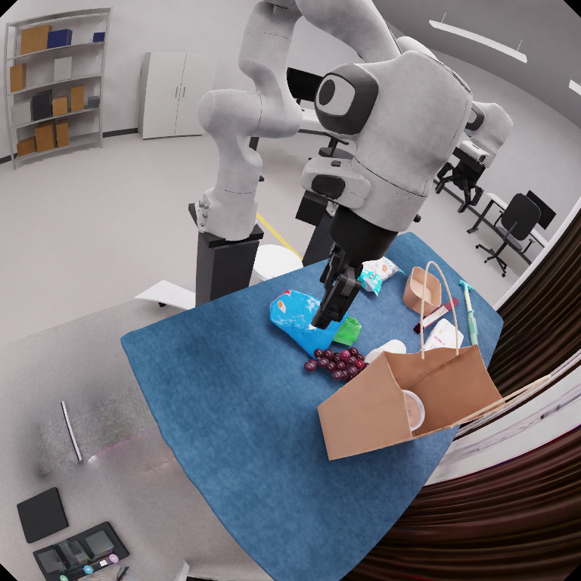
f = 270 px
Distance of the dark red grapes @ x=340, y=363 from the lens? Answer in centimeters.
53 cm
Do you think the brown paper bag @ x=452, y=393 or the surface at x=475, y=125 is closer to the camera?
the brown paper bag @ x=452, y=393
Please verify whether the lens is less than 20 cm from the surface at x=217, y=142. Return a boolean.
false
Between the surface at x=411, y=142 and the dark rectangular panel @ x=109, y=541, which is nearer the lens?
the surface at x=411, y=142
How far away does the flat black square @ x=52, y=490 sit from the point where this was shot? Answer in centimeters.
57 cm
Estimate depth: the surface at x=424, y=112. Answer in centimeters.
18 cm
